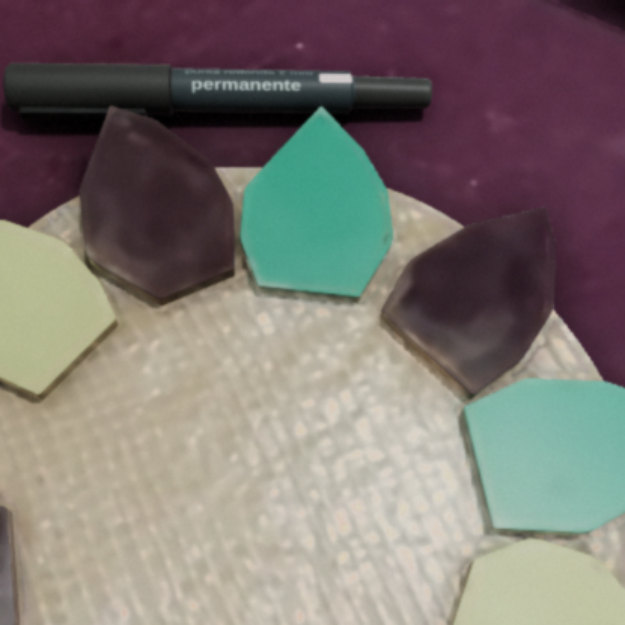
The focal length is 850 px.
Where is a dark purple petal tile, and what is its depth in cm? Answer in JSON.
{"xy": [479, 323], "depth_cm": 24.5}
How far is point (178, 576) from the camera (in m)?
0.221
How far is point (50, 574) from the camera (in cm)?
22.0
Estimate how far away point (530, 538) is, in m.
0.222
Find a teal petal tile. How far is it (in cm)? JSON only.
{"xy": [589, 435], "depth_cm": 23.3}
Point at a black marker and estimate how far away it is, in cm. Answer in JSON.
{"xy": [83, 98], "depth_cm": 27.1}
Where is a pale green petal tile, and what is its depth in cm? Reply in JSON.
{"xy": [15, 317], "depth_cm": 24.1}
